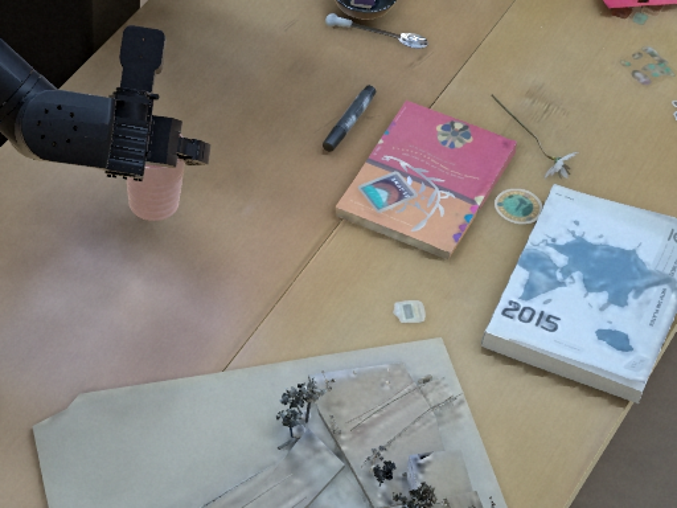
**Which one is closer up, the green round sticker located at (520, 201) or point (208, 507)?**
The nearer one is point (208, 507).

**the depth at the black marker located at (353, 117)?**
Roughly 2.64 m.

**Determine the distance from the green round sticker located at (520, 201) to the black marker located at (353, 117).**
Best guess: 0.26 m.

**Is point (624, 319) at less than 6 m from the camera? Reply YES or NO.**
YES

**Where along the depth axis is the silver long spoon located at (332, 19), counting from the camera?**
I'd estimate 2.78 m.

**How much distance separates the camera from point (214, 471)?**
Point (214, 471) sits about 2.25 m away.

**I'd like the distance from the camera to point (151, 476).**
2.24 m, roughly.

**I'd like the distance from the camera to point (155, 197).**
Maybe 2.41 m.

